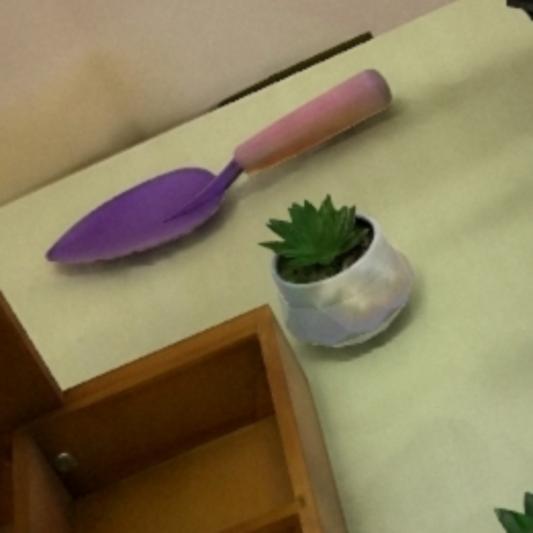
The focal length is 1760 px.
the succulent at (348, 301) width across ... 0.060 m
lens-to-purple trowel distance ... 0.975 m
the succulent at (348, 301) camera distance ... 0.806 m
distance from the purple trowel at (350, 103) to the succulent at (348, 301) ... 0.201 m
